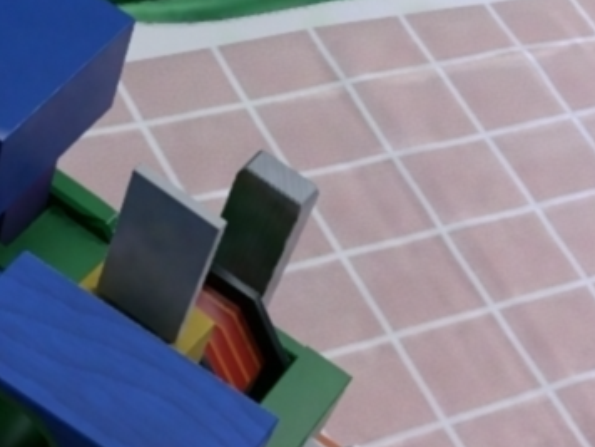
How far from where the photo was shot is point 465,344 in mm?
593

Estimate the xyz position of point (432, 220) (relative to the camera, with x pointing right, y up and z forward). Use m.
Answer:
(0.053, 0.001, 0.629)

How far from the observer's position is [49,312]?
0.720 feet

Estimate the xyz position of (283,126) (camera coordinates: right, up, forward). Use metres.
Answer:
(-0.006, 0.038, 0.639)

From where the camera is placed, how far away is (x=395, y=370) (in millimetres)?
575

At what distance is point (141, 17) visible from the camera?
25.72 inches

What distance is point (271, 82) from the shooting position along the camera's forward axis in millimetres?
653

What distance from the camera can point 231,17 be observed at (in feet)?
2.201

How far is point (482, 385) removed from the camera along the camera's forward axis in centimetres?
58.3

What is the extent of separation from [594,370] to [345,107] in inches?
5.80

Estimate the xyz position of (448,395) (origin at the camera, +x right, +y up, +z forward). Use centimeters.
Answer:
(5.4, -6.2, 57.5)

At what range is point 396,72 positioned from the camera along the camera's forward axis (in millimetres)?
679

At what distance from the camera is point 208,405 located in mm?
217
